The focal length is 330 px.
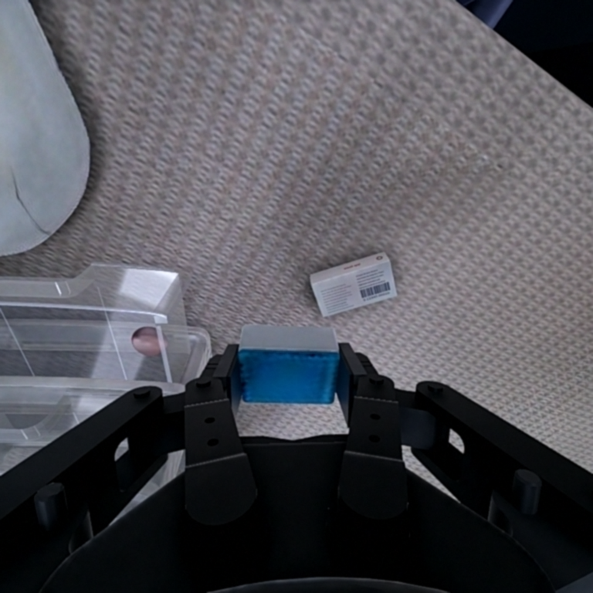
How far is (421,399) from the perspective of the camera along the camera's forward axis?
106 millimetres

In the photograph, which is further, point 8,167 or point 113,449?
point 8,167

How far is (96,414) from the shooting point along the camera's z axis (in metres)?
0.094

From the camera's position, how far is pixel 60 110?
0.174 m

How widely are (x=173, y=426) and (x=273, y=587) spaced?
88 millimetres

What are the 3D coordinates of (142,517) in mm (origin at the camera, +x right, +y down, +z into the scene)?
(-29, 42, 62)

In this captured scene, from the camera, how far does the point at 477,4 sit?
433 mm

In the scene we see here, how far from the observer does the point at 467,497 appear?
90mm

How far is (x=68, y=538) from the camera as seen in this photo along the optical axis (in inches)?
2.55

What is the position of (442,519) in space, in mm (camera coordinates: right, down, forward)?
(27, 42, 62)

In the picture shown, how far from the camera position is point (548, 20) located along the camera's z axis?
0.343 m

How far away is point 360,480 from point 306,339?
8.9cm

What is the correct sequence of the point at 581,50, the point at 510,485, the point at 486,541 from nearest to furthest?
the point at 486,541 < the point at 510,485 < the point at 581,50

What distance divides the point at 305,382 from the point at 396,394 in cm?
4.6

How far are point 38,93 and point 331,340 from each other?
20.1 centimetres

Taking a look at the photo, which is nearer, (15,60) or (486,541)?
(486,541)

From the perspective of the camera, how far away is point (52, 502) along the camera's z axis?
66mm

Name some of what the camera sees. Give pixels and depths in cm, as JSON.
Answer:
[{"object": "small white box", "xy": [370, 272], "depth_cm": 22.4}]
